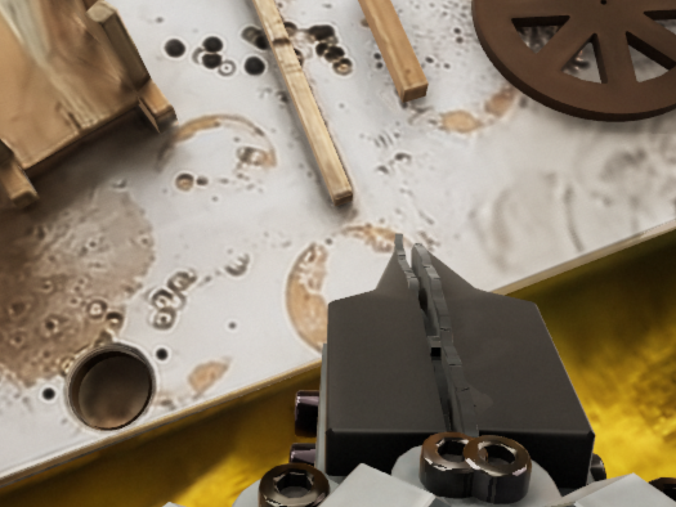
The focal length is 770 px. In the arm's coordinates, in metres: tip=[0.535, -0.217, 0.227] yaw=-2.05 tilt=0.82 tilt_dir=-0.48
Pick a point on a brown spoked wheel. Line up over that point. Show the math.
Brown spoked wheel: pixel (590, 5)
Where the gripper would land: (361, 453)
Offset right in the picture: about 0.112 m
Offset up in the picture: about 0.218 m
Picture right, in the arm's axes = (cos(yaw), sin(yaw)) = (cos(-2.05), sin(-2.05)) = (-0.461, -0.887)
Picture up, in the arm's axes = (-sin(yaw), cos(yaw)) = (0.887, -0.461)
Move = offset right * picture right + offset up * picture up = 0.112 * (-0.461, -0.887) + 0.218 * (0.887, -0.461) = (0.142, -0.200) m
Target = tip + move = (0.535, -0.217) + (0.142, -0.200) = (0.677, -0.417) m
Length of the move = sqrt(0.142^2 + (-0.200)^2) = 0.245 m
Lined up before the move (within 0.02 m)? 0.245 >= 0.02, so no
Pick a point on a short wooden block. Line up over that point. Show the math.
Short wooden block: pixel (397, 55)
Where the gripper would land: (361, 453)
Offset right in the picture: about 0.015 m
Offset up in the picture: about 0.184 m
Picture right, in the arm's axes = (cos(yaw), sin(yaw)) = (cos(-2.05), sin(-2.05)) = (-0.461, -0.887)
Picture up, in the arm's axes = (-sin(yaw), cos(yaw)) = (0.887, -0.461)
Move = offset right * picture right + offset up * picture up = 0.015 * (-0.461, -0.887) + 0.184 * (0.887, -0.461) = (0.156, -0.098) m
Target = tip + move = (0.535, -0.217) + (0.156, -0.098) = (0.691, -0.315) m
Length of the move = sqrt(0.156^2 + (-0.098)^2) = 0.184 m
Lined up before the move (within 0.02 m)? 0.184 >= 0.02, so no
